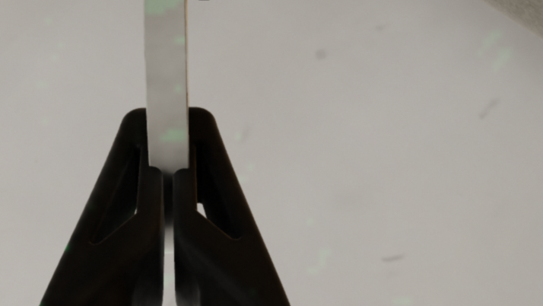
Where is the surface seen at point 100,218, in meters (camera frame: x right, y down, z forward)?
(-0.018, 0.007, 0.077)

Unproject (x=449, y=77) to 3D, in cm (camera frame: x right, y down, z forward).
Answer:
(12.7, -5.4, 53.0)

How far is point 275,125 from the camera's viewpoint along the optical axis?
543mm

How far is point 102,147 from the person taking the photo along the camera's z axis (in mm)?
567

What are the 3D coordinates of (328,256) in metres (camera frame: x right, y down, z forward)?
(0.037, 0.069, 0.492)

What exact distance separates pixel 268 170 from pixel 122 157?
443mm

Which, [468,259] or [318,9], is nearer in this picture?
[468,259]

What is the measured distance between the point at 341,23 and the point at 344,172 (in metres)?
0.125

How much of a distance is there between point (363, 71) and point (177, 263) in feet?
1.572

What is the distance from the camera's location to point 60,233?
0.542 metres

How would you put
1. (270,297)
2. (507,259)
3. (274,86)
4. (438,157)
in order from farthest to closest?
(274,86) > (438,157) > (507,259) > (270,297)

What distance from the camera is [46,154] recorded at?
1.887ft

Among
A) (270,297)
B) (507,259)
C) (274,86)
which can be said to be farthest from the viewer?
(274,86)

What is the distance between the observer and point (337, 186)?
0.512 meters

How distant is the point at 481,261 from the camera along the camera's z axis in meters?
0.470

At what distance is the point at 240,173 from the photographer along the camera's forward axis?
0.532 metres

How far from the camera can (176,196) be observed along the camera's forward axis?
0.266 ft

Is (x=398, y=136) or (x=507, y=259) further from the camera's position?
(x=398, y=136)

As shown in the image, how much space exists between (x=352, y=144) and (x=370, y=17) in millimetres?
108

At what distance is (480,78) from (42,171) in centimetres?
33.6

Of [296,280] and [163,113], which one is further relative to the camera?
[296,280]

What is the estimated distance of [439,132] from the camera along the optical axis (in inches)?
20.21

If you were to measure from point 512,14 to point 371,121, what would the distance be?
0.497ft
